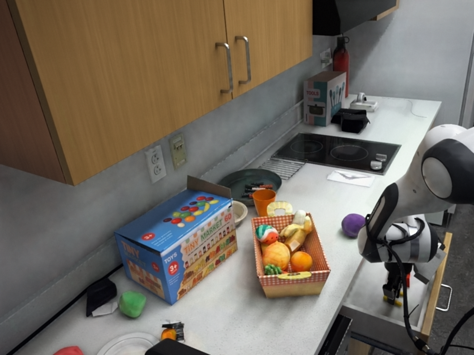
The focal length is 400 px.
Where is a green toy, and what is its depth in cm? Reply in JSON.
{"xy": [129, 303], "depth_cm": 100.2}
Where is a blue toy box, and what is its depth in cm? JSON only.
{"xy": [163, 240], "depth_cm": 100.5}
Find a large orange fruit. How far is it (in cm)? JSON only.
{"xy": [273, 254], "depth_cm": 105.5}
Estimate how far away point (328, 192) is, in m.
1.480
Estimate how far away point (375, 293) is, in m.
1.235
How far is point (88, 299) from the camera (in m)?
1.050
